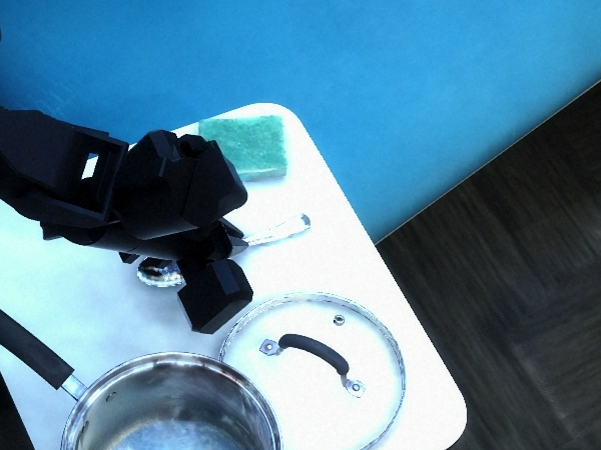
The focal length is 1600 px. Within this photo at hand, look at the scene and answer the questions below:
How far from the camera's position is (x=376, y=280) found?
1471mm

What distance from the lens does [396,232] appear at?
2.22m

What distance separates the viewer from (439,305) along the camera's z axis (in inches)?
85.24

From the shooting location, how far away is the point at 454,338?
2140 mm

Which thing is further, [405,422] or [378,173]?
[378,173]

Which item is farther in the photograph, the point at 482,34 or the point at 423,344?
the point at 482,34

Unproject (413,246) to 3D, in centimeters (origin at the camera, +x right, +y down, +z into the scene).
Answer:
(15.6, 3.0, 221.2)

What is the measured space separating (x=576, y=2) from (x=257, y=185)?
554 millimetres

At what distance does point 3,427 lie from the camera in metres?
2.05

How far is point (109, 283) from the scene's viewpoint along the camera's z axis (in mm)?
1459

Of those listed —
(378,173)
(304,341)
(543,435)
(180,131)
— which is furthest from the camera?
(543,435)

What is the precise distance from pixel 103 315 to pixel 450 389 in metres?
0.32

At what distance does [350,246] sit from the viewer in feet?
4.88

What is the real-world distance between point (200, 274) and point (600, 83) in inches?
45.77

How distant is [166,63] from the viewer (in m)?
1.79

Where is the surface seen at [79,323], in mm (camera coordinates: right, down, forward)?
(-198, 88, 1437)

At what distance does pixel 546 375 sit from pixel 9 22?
0.84m
